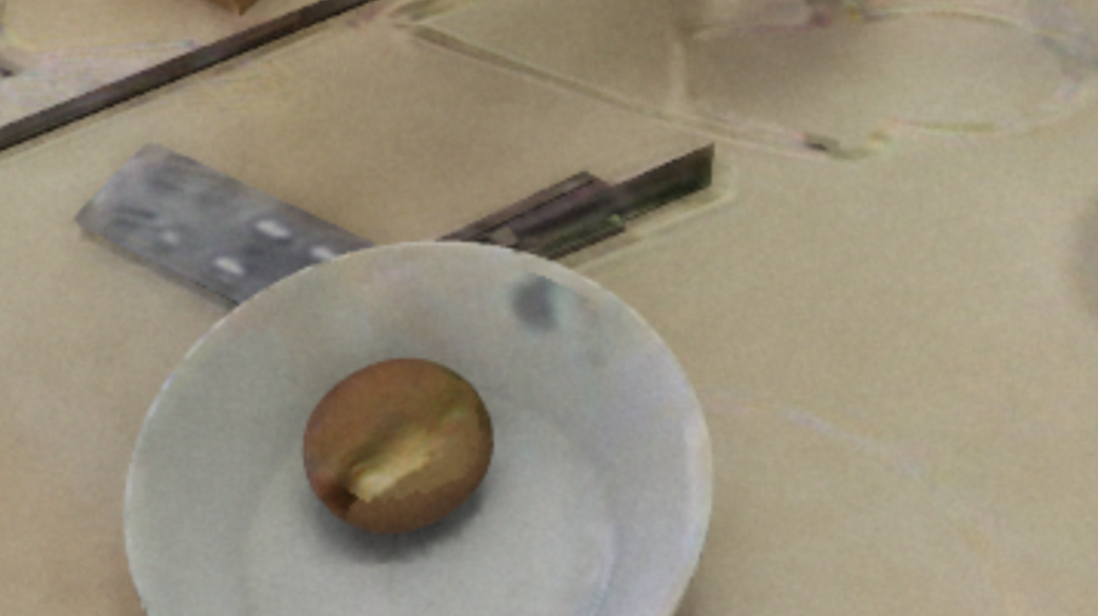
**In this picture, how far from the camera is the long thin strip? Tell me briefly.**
Looks like 77.8 cm.

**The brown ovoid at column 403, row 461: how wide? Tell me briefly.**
Approximately 5.9 cm.

